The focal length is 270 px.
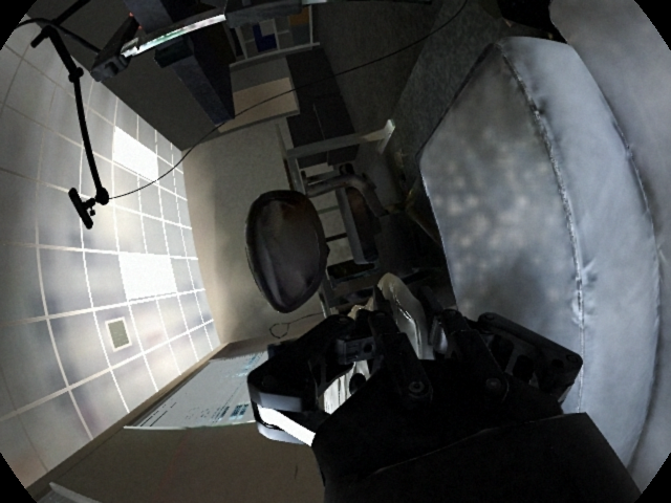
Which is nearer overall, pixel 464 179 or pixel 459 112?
pixel 459 112

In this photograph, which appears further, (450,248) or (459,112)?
(450,248)

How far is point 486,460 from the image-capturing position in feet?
0.094

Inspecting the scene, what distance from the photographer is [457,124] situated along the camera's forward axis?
0.752 feet

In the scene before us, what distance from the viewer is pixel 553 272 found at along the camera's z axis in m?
0.155

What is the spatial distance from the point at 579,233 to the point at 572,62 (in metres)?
0.150

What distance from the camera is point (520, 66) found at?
129 mm

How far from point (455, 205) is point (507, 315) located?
0.137 m

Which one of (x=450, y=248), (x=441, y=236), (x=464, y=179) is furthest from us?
(x=441, y=236)

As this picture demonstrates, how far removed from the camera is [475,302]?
0.944ft

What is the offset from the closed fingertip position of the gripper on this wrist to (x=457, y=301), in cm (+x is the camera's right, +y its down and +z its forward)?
(13.2, 4.0, 18.4)

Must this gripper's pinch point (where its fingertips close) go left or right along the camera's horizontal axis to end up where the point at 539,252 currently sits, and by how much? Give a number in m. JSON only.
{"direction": "right", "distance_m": 0.115}

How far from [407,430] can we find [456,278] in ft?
1.009

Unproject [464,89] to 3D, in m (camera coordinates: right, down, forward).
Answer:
(0.120, -0.150, 0.198)

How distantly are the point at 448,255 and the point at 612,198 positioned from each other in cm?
24.0

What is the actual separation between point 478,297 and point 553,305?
0.391ft

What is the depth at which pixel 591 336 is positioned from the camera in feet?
0.418

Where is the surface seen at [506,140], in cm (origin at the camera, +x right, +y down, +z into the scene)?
(13.3, -8.6, 16.8)

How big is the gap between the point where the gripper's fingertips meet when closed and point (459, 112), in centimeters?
19.1

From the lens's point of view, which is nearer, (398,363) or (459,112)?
(398,363)

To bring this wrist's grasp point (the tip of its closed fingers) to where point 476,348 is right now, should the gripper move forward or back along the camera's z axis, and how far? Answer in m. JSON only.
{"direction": "back", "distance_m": 0.082}

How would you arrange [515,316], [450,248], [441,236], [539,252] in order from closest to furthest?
[539,252], [515,316], [450,248], [441,236]

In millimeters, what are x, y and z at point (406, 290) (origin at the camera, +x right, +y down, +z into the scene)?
(38, 21, 141)

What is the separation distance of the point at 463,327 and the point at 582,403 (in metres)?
0.175

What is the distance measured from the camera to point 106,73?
0.372 feet

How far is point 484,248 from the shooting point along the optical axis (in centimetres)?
24.5

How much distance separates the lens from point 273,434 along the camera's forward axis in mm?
77
